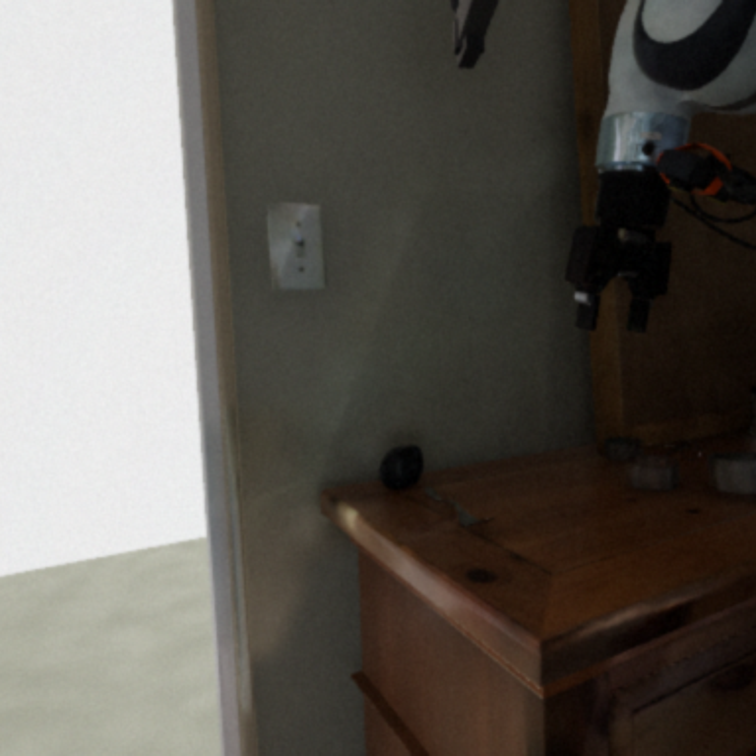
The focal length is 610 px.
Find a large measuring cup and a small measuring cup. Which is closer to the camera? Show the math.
Large measuring cup: at (737, 467), depth ~ 76.2 cm
Small measuring cup: at (636, 445), depth ~ 96.6 cm
Comparison: 76.2 < 96.6
Closer to the camera: large measuring cup
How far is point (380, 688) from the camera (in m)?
0.837
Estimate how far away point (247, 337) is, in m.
0.821
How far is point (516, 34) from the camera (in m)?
1.004
